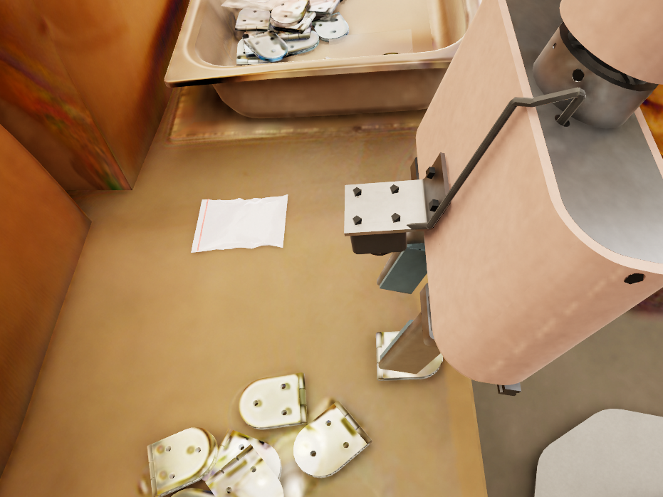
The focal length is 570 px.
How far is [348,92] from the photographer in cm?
48.2

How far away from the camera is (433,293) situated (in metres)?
0.223

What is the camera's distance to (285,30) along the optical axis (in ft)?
1.904

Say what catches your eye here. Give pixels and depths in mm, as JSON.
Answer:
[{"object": "white zip bag", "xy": [219, 223], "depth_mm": 455}, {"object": "silver hinge", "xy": [275, 47], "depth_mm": 563}]

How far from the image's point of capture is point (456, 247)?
209 mm

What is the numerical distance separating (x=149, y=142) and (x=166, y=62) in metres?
0.086

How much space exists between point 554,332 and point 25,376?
34.6cm

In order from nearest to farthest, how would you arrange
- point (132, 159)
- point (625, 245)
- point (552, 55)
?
point (625, 245), point (552, 55), point (132, 159)

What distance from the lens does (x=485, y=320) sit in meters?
0.187

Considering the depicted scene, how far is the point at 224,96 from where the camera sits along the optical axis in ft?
1.667

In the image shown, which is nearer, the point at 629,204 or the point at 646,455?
the point at 629,204

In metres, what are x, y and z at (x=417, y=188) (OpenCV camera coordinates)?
(0.037, -0.026, 0.245)

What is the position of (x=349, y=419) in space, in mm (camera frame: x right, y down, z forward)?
(11, 104, 346)

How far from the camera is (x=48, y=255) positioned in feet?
1.357

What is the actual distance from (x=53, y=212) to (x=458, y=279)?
1.105ft

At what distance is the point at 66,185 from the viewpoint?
500 millimetres

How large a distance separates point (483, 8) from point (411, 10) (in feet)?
1.318

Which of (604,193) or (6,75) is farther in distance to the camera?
(6,75)
